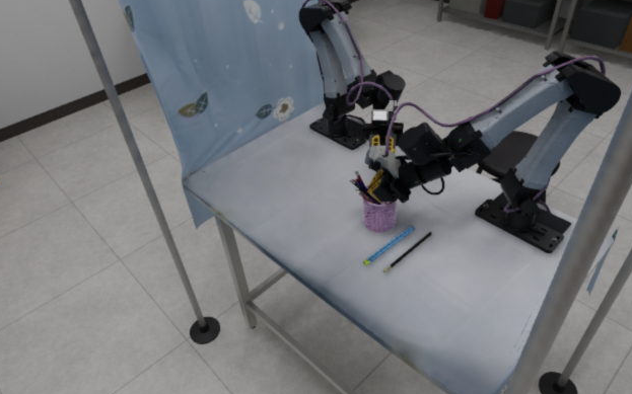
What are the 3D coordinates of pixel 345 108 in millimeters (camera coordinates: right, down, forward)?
(88, -264, 1365)

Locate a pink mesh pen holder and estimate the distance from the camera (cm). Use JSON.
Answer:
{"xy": [375, 224], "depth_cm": 115.2}

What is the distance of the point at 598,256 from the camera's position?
1.030 metres

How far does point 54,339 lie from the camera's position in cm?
183.1

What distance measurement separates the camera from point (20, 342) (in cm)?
183.1

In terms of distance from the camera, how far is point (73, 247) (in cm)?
222.2

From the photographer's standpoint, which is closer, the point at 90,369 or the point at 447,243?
the point at 447,243

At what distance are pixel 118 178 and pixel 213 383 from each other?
1.463 m

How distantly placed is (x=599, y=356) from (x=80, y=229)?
233.9 cm

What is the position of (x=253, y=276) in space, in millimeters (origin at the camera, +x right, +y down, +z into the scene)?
(-276, 347, 2012)

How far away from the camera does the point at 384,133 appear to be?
1.166 metres

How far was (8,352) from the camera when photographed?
179.9 centimetres

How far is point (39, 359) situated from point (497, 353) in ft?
5.598

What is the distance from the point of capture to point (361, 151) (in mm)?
1399

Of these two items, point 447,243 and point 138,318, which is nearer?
point 447,243

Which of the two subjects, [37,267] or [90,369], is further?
[37,267]

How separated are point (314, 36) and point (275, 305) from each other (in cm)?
109.3

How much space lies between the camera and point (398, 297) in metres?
0.983
